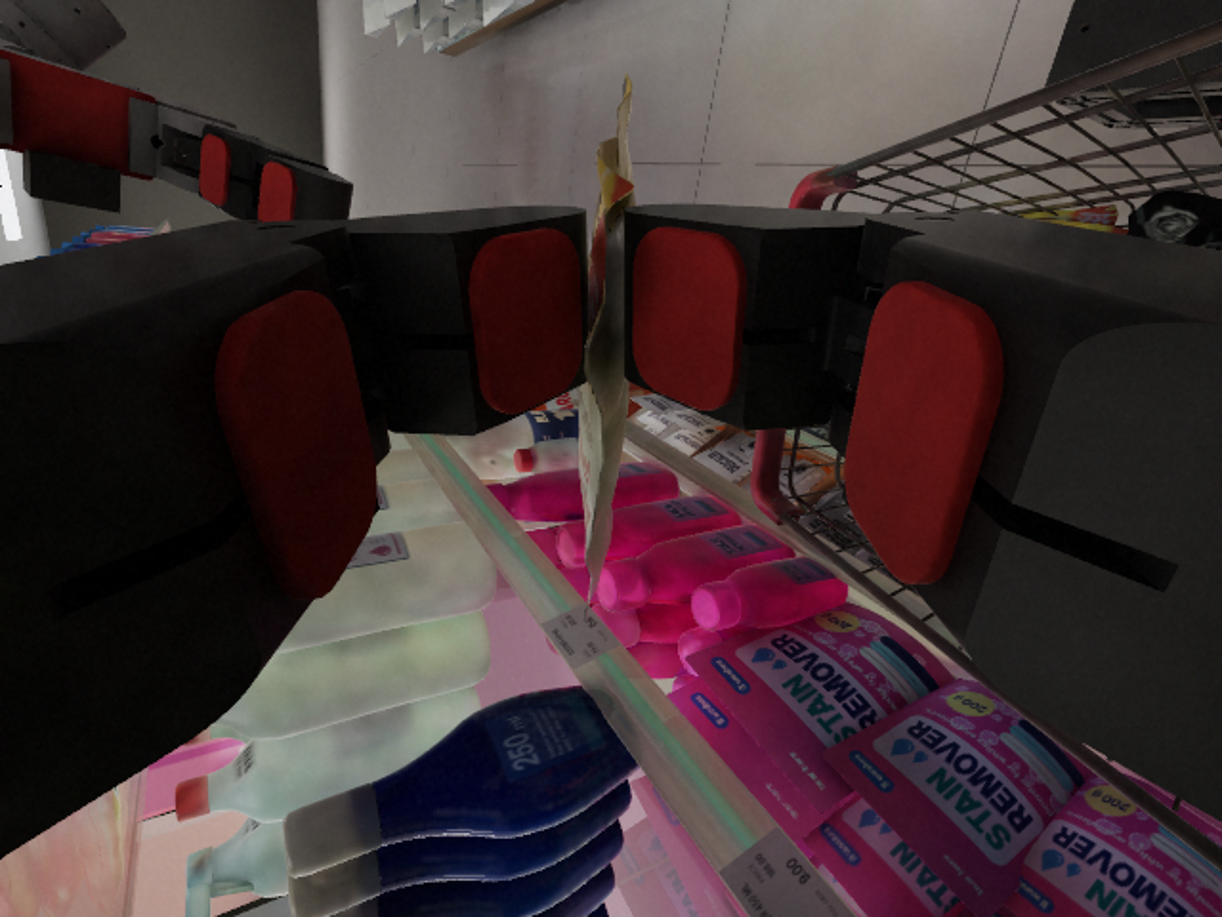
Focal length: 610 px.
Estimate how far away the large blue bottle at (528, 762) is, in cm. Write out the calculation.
True size ≈ 13.1 cm
Endpoints: (380, 822), (612, 729)
Size in pixels = sqrt((612 - 380)^2 + (822 - 729)^2) = 250 px
Depth = focal length * true size / size in pixels = 610 * 13.1 / 250 = 32.0 cm
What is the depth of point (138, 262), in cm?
7.1
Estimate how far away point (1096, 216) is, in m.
0.570
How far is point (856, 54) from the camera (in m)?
1.309
